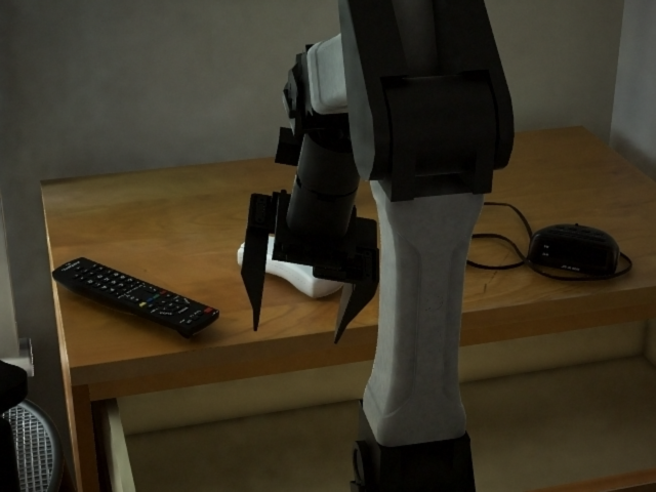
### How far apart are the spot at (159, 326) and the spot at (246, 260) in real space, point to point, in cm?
23.2 centimetres

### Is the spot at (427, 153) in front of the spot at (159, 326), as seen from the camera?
yes

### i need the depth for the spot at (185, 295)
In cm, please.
131.8 centimetres

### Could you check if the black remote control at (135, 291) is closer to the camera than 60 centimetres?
no

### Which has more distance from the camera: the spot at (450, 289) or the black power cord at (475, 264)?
the black power cord at (475, 264)

